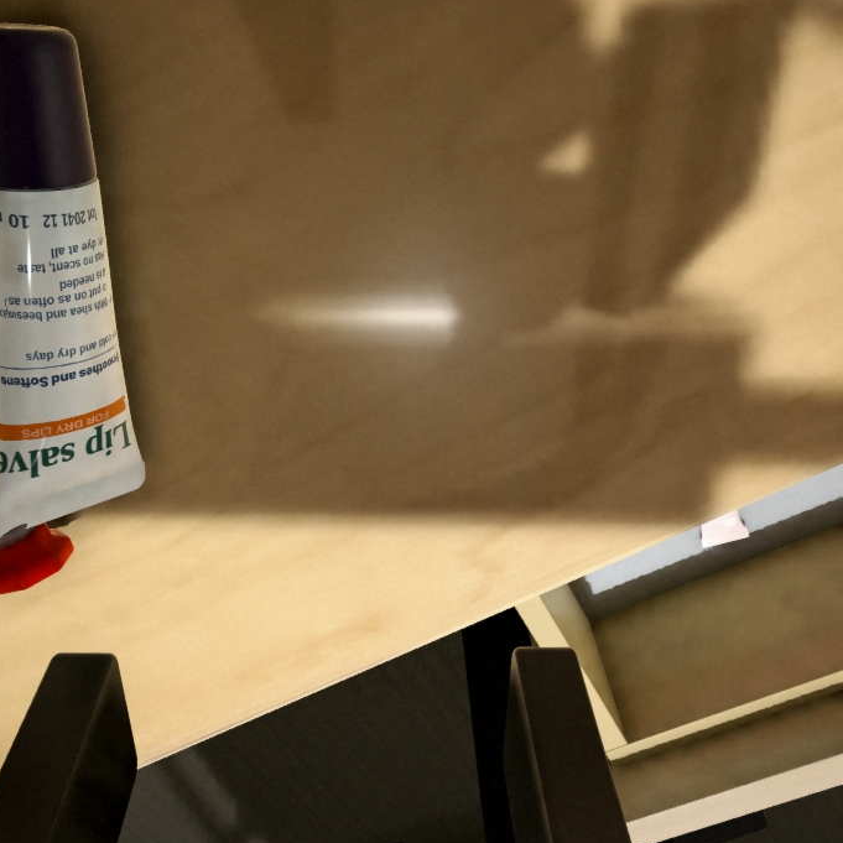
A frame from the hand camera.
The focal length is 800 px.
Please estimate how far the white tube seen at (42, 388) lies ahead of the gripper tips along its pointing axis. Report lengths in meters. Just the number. 0.043
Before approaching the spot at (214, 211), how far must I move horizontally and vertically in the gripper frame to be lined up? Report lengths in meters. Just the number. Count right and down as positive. [-0.019, -0.046]
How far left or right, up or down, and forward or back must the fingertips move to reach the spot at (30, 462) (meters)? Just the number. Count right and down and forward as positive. [-0.051, -0.007, +0.042]
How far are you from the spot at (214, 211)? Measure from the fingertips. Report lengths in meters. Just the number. 0.078
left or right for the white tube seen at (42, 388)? left
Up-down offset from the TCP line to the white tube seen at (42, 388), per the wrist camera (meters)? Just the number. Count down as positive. -0.021
